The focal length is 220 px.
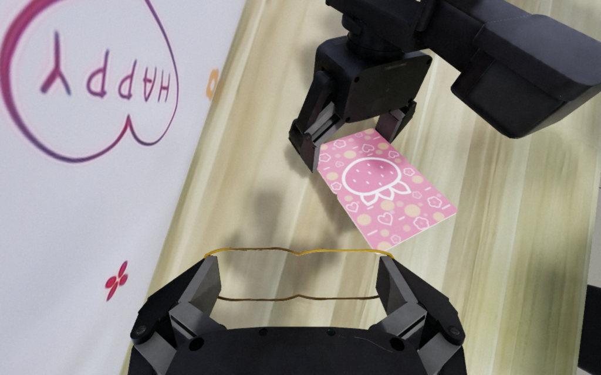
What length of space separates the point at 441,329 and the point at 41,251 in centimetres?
20.6

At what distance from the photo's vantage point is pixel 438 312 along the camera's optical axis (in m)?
0.104

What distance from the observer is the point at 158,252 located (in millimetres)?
298

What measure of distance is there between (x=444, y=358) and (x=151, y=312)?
127mm

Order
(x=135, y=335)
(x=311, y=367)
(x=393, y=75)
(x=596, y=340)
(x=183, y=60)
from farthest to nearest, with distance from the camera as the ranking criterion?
(x=596, y=340) > (x=183, y=60) > (x=393, y=75) > (x=135, y=335) > (x=311, y=367)

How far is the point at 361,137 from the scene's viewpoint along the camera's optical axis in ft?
0.898

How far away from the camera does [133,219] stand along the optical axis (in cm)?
20.5

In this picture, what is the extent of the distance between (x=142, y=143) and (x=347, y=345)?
0.667 feet

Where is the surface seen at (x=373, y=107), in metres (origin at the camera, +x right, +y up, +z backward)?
(0.062, 0.068, -0.189)

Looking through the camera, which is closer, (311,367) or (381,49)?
(311,367)

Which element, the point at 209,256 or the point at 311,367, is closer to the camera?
the point at 311,367

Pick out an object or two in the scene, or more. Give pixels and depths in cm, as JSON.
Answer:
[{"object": "thin brown-orange cord", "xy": [367, 251], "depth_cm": 13.9}]

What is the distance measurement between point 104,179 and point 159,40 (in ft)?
0.357

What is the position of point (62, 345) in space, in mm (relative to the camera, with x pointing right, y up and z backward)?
(-175, -117, -164)

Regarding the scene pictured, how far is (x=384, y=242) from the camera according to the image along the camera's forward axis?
0.194 metres

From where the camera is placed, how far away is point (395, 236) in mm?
198

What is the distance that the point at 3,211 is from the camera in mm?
98

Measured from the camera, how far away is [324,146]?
0.860 feet
